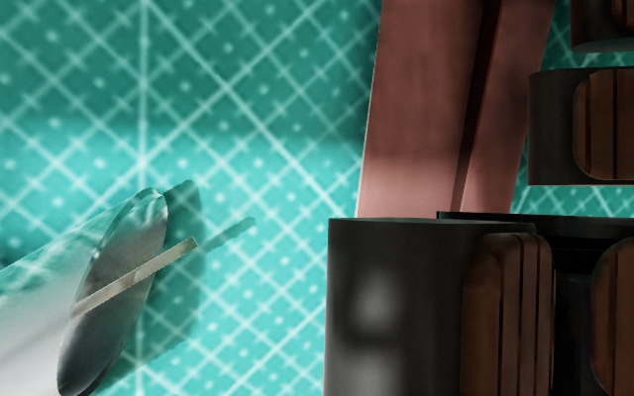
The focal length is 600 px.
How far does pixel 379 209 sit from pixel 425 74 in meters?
0.025

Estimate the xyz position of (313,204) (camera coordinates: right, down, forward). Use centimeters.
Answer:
(-0.1, 0.1, 12.0)

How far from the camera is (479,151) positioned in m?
0.110

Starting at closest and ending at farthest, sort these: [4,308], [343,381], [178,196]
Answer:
[343,381]
[4,308]
[178,196]

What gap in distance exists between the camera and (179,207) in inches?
4.36

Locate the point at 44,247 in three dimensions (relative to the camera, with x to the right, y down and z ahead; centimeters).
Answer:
(-4.2, 0.8, 9.3)

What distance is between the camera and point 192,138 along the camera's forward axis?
0.352ft

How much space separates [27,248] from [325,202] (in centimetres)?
5.5

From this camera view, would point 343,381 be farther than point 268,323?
No

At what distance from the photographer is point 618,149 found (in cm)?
9.5

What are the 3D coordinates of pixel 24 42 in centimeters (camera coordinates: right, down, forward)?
(-4.6, -2.4, 9.4)

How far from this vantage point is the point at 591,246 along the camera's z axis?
0.236 ft

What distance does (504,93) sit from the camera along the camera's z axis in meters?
0.108

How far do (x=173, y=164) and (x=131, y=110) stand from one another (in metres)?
0.012

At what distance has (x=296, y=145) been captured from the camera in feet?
0.375

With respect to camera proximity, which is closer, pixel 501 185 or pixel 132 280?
pixel 132 280

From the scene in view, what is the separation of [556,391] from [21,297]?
0.072m

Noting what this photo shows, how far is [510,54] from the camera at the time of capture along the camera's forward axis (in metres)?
0.106

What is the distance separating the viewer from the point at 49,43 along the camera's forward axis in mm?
95

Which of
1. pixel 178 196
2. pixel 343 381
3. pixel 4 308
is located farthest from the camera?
pixel 178 196

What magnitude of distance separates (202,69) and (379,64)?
0.101ft

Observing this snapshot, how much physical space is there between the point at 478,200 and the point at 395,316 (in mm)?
76

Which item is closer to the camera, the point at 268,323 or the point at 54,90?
the point at 54,90
